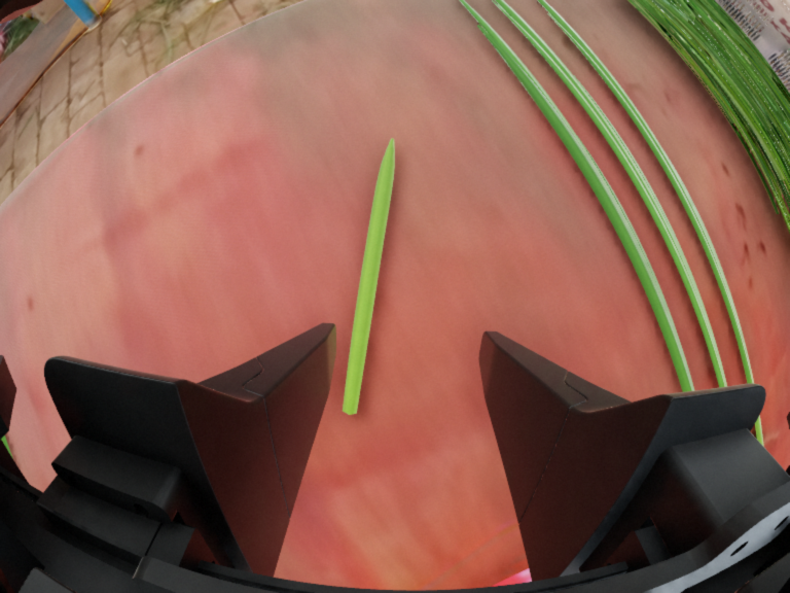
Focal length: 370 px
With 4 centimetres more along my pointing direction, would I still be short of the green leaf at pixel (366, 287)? No
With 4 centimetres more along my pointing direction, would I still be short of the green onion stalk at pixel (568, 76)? Yes
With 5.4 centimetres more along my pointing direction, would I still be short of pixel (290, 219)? No
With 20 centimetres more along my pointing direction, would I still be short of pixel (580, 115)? No
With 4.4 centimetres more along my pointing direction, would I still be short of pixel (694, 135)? Yes
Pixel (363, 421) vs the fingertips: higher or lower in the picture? In the picture, pixel (363, 421) appears lower than the fingertips.
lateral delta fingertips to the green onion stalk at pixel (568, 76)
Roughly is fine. Maybe 8 centimetres to the right.
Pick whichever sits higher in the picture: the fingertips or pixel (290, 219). Pixel (290, 219) is higher in the picture.
